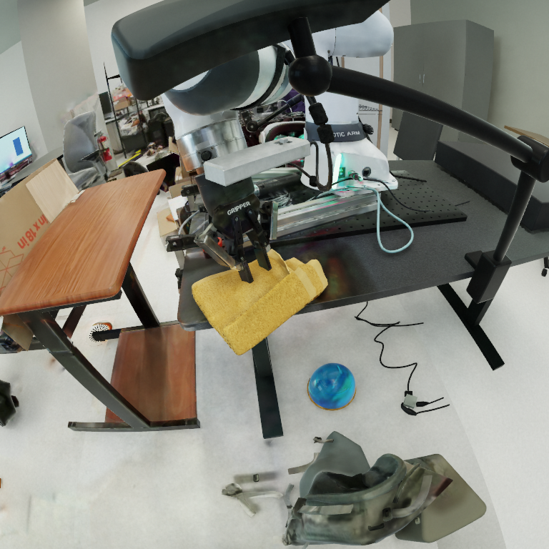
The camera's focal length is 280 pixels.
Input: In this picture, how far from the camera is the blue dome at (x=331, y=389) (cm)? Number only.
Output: 91
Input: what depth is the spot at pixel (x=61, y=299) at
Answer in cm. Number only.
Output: 40
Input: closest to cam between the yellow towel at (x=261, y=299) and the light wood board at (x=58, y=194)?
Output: yellow towel
